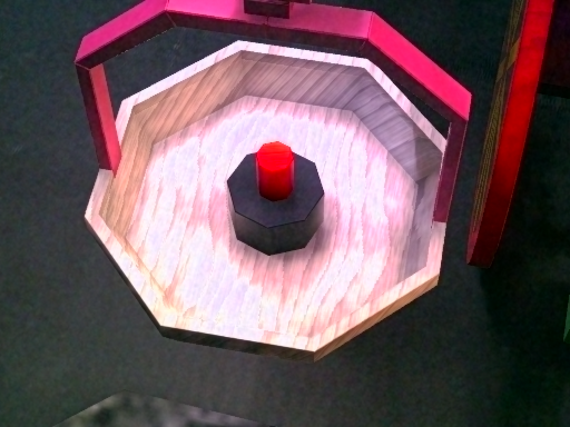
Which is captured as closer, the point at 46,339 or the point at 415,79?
the point at 415,79

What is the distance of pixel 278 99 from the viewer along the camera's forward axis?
13.57 inches

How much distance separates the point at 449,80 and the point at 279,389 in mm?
181

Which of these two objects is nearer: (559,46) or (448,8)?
(559,46)

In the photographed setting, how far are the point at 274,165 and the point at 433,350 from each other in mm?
153

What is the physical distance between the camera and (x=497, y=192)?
0.35 metres

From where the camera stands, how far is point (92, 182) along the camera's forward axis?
0.47 metres

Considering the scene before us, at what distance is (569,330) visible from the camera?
339mm

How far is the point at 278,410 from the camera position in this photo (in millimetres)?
415

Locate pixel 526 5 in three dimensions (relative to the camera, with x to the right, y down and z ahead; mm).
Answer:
(70, -61, 347)

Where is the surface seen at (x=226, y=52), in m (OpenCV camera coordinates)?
(-0.016, -0.045, 0.336)

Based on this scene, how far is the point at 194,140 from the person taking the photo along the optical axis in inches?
13.27

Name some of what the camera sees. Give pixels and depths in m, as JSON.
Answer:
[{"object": "octagonal container", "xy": [261, 309], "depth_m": 0.309}, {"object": "cart", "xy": [546, 68], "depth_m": 0.385}, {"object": "weight", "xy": [267, 218], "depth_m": 0.306}]

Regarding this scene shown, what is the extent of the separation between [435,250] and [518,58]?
70 millimetres

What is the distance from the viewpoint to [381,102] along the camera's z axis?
0.33 meters

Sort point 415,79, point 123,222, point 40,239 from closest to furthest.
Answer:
point 415,79, point 123,222, point 40,239

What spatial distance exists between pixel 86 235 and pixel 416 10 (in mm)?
173

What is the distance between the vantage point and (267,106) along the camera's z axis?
344mm
